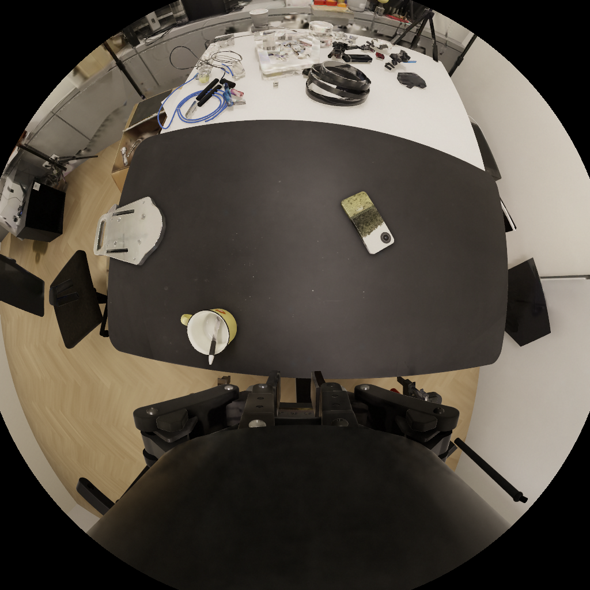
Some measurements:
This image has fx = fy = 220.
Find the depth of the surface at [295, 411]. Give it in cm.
43.9 cm.
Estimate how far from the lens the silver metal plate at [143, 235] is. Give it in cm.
46.7 cm.
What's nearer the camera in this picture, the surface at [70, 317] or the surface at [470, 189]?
The surface at [470, 189].
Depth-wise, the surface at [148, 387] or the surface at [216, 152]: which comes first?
The surface at [216, 152].
